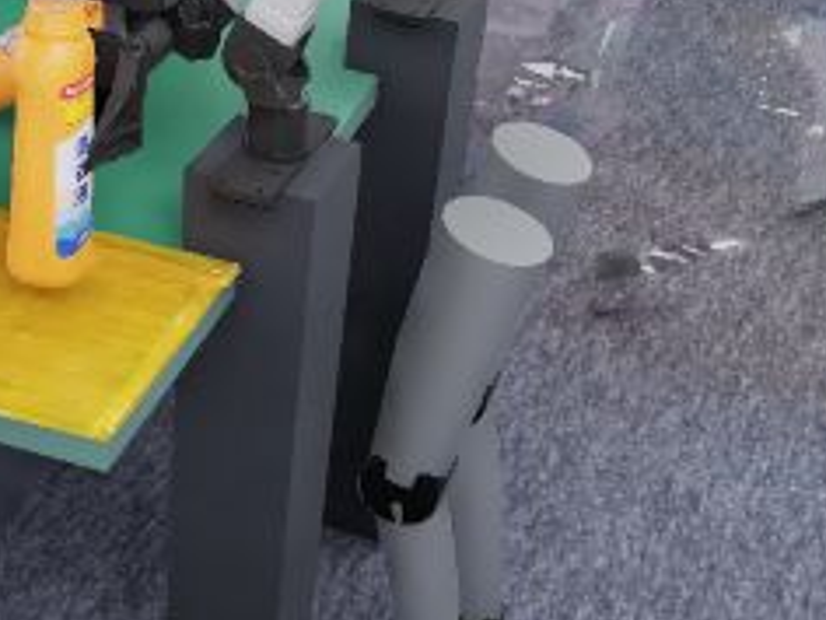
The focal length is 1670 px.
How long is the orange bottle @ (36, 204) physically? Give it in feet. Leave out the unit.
0.8
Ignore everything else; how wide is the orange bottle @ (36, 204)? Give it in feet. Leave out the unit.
0.2
